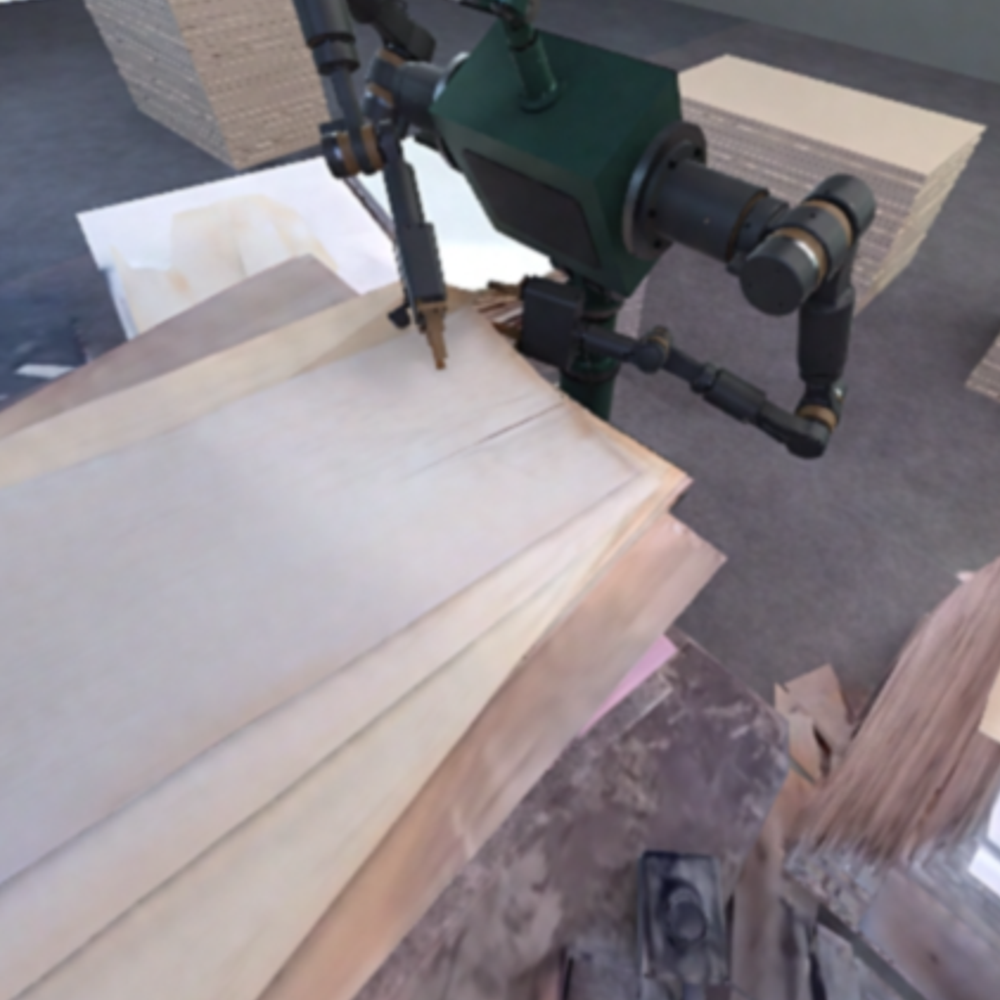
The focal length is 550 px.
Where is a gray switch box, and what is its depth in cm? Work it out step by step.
Position in the image: (688, 889)
Edges: (637, 927), (725, 927)
Size in pixels = 725 - 637 = 88 px
Real size: about 7.6 cm
Depth = focal length * real size / size in pixels = 550 * 7.6 / 88 = 47.5 cm
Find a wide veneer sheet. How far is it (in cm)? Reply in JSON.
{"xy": [22, 920], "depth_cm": 43.9}
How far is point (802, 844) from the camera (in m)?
1.07
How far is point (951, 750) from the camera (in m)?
0.80
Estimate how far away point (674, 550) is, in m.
0.70
